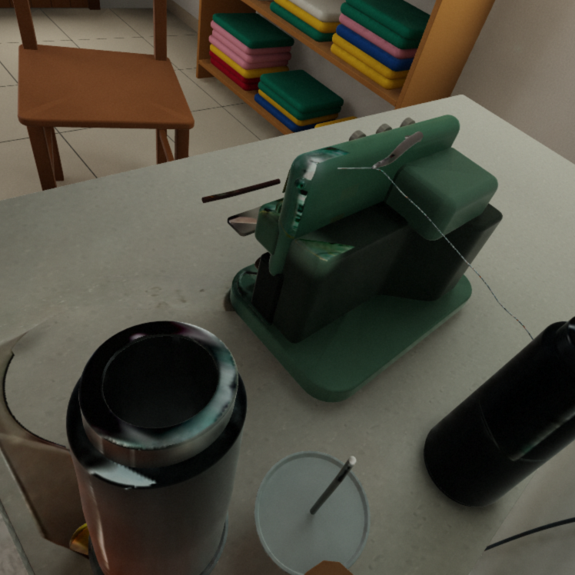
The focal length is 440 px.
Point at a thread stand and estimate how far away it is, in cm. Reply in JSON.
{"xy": [314, 514], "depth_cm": 30.2}
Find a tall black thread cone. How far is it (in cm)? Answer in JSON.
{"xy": [174, 506], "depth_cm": 15.1}
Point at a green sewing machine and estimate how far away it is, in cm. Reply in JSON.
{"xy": [357, 309], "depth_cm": 46.1}
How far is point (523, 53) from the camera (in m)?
1.497
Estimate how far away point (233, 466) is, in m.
0.171
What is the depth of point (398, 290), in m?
0.478
